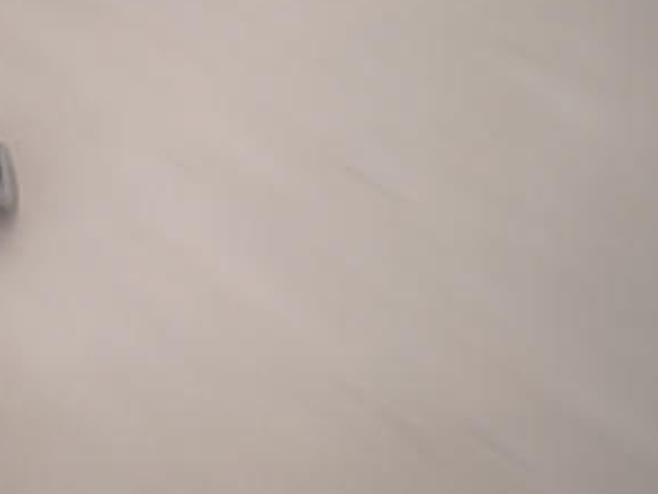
[request] What's the depth to point 149,41 in cm? Roughly is fine.
[reply] 15
[request] please estimate depth for point 454,124
I need it in cm. Roughly is fine.
[reply] 14
[request] Give the depth of point 443,346 relative to the camera. I need it in cm. Roughly is fine.
[reply] 13
[request] Can you tell if point 198,394 is more than 20cm away from the camera? Answer yes or no.
[reply] No
[request] How far do you reckon point 322,412 is from point 149,41 in cm? Roughly is fine.
[reply] 5
[request] How far does point 322,412 lie from the point of view of this shot in cm? Roughly is fine.
[reply] 13
